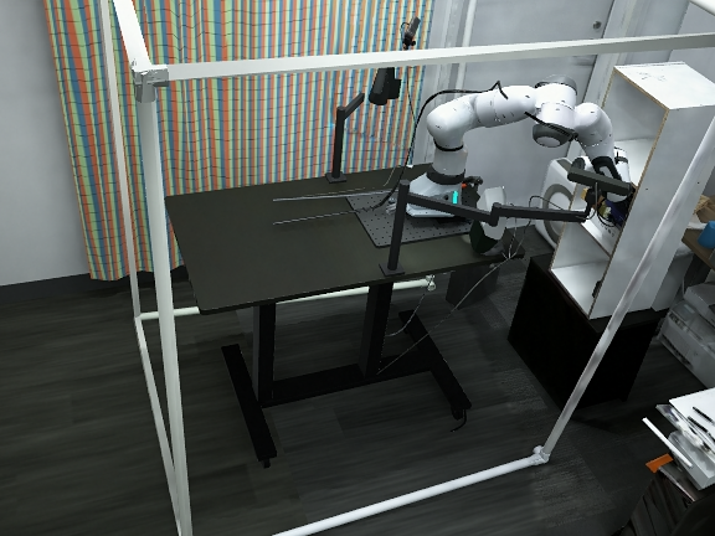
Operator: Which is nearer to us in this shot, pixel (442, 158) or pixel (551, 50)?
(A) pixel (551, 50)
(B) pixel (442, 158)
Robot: A
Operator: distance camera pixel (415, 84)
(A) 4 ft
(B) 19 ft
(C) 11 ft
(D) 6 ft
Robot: C
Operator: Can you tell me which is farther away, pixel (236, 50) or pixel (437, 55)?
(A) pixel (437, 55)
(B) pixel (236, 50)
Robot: B
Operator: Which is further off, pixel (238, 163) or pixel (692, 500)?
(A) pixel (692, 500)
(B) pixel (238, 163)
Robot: B
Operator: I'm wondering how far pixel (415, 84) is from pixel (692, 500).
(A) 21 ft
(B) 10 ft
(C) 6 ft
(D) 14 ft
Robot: C
